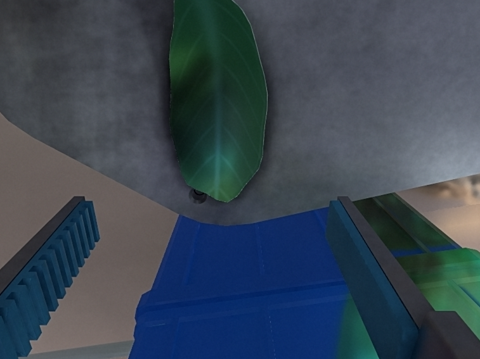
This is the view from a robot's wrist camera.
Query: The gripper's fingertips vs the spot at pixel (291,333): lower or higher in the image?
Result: higher
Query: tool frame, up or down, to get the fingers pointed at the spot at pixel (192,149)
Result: down
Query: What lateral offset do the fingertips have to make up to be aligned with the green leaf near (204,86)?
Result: left: 0.4 in
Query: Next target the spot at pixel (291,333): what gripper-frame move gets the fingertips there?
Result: right: 2.6 in, then down: 8.4 in, then forward: 4.4 in
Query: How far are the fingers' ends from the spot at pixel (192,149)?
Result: 3.6 in
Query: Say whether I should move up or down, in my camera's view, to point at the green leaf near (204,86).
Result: up
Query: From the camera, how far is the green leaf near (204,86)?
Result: 7.0 in
